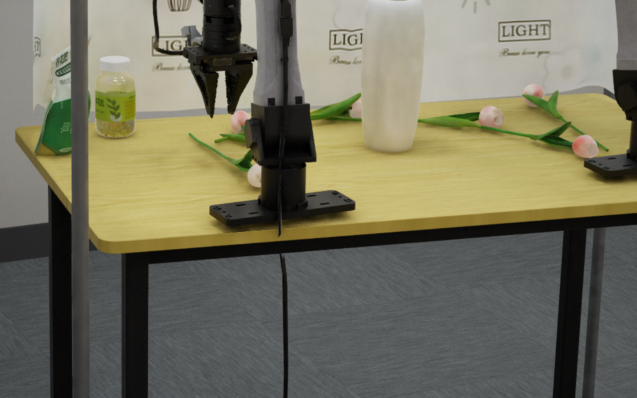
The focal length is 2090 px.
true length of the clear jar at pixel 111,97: 0.10 m
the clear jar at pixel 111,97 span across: 0.06 m
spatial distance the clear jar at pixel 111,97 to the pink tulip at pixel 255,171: 0.35 m
